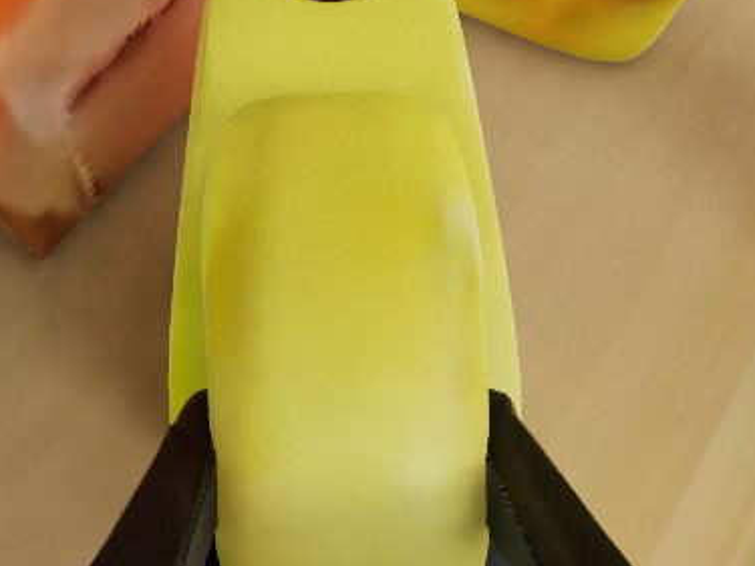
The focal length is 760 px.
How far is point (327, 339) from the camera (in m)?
0.085
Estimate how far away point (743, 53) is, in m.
0.376
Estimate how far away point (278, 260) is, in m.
0.093
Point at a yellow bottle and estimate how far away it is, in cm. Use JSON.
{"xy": [401, 293], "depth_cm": 8.9}
